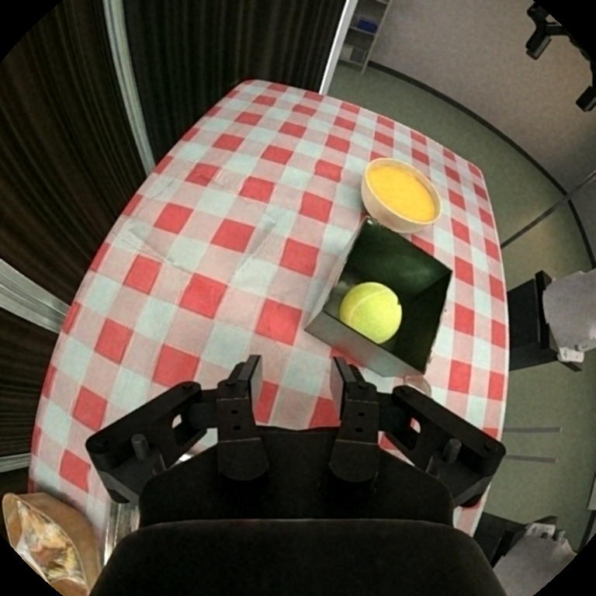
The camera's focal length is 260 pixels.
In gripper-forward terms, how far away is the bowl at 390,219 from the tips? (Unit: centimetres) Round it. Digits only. 16
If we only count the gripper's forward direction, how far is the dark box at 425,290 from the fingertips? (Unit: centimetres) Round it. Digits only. 13
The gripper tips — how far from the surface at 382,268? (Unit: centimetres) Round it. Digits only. 18
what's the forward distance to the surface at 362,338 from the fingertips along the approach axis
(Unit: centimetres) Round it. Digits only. 5
